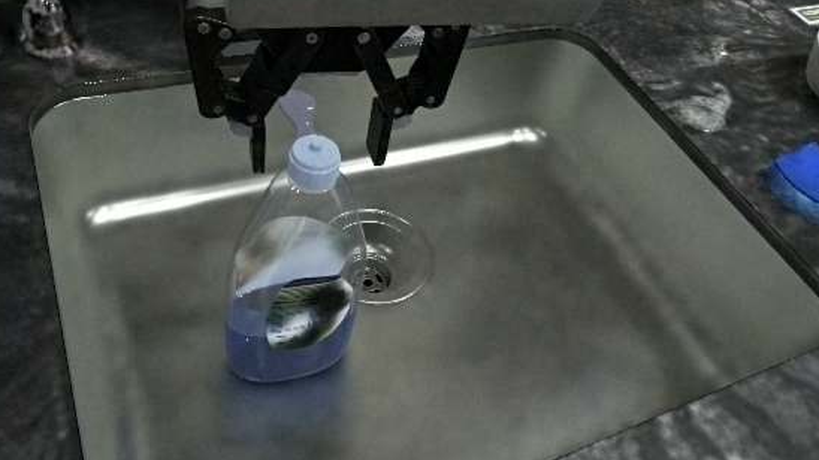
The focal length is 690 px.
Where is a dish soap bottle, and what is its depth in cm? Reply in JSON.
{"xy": [284, 333], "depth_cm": 50.9}
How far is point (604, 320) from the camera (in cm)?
65.9
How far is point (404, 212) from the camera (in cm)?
71.0
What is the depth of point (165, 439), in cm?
51.0
